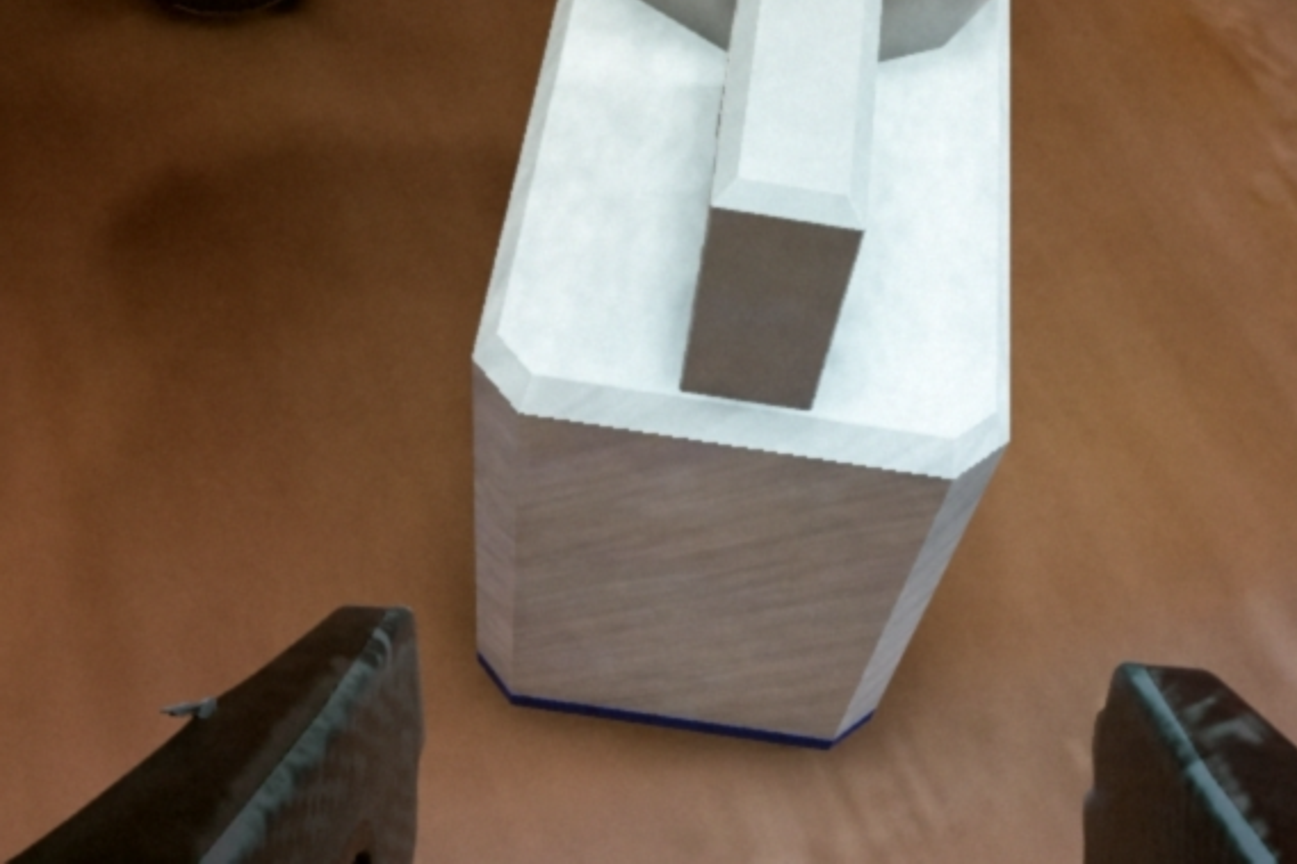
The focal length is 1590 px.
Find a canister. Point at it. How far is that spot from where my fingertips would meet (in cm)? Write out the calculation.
Where the fingertips would meet: pixel (764, 707), depth ≈ 9.9 cm
Canister: pixel (700, 571), depth ≈ 18.9 cm
Ahead = object depth - fingertip depth = 18.9 - 9.9 = 9.0 cm
Right of the fingertips ≈ -0.6 cm
Down from the fingertips ≈ 0.1 cm
Distance = √(ahead² + right² + down²) = √(9.0² + (-0.6)² + 0.1²) = 9.0 cm
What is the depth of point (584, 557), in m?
0.189
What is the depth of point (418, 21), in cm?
30.2
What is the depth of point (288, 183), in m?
0.276
